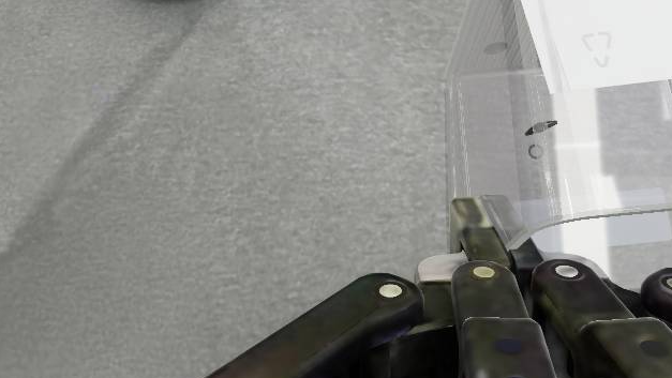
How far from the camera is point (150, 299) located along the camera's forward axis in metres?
0.298

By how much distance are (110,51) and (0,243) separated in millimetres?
110

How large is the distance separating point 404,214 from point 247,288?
7.9cm

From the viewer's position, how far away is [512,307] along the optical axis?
0.113 metres

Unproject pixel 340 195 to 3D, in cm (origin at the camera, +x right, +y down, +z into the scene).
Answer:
(0.2, 0.3, 31.1)

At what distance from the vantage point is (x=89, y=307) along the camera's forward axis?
29.8 cm

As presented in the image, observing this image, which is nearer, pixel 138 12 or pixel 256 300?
pixel 256 300

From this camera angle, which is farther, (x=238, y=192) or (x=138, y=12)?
(x=138, y=12)

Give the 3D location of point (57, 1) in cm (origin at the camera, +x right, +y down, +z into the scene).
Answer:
(-15.0, -10.1, 35.8)

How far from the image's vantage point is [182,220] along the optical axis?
1.019 ft

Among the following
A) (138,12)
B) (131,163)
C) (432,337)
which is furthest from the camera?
(138,12)

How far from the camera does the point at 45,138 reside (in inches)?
12.97

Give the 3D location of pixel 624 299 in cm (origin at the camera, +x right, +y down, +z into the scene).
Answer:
(5.4, 2.1, 12.6)

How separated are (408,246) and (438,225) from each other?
0.67 inches

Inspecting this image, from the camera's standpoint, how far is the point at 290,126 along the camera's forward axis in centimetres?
32.4

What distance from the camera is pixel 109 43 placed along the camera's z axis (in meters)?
0.347

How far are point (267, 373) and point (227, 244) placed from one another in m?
0.209

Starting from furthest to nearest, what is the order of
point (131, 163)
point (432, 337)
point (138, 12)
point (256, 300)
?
point (138, 12) → point (131, 163) → point (256, 300) → point (432, 337)

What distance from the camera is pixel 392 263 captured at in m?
0.298

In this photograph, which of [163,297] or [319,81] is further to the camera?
[319,81]

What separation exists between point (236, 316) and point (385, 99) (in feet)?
0.413

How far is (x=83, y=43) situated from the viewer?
34.8 centimetres
